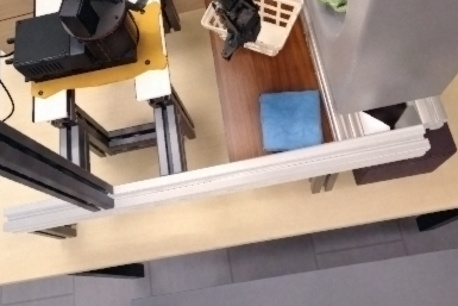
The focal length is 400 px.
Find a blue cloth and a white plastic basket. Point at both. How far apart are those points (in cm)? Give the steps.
Blue cloth: pixel (289, 111), depth: about 67.5 cm
White plastic basket: pixel (277, 35), depth: about 71.6 cm
Difference in the image plane: about 14.0 cm
Depth difference = 71.6 - 67.5 = 4.1 cm
Total distance = sqrt(difference in the image plane^2 + depth difference^2) = sqrt(14.0^2 + 4.1^2) = 14.6 cm
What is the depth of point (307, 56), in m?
0.715
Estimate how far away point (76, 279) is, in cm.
155.3
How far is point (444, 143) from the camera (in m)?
0.632
